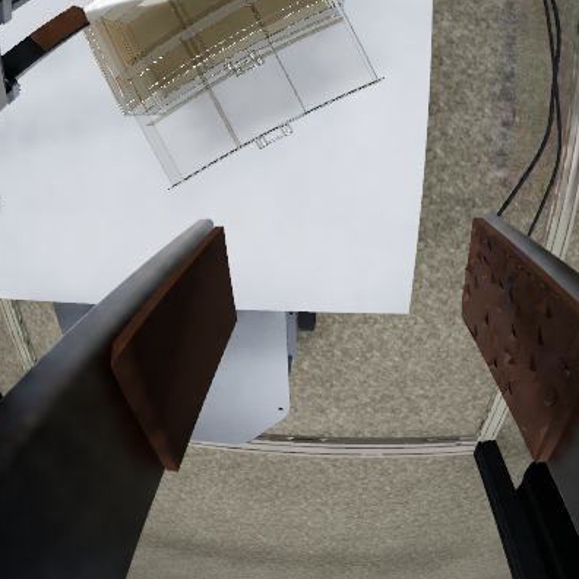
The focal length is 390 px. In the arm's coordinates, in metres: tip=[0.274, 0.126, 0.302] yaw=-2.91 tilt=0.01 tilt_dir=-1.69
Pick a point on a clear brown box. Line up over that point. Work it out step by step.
Clear brown box: pixel (201, 54)
Going straight down, the gripper lands at: (336, 145)
Error right in the image ≈ -0.117 m
Error up in the image ≈ 0.101 m
Image right, in the arm's axes = (cos(yaw), sin(yaw)) = (cos(-2.91), sin(-2.91)) = (-0.973, -0.230)
Image up, in the arm's axes = (-sin(yaw), cos(yaw)) = (0.230, -0.973)
Move = error right × image right + error up × image up = -0.117 × (-0.973, -0.230) + 0.101 × (0.230, -0.973) = (0.137, -0.071) m
New position = tip + move = (0.274, 0.126) + (0.137, -0.071) = (0.411, 0.055) m
Length of the move = √(0.137² + (-0.071)²) = 0.154 m
Lined up already (within 0.02 m)? 0.154 ≥ 0.02, so no
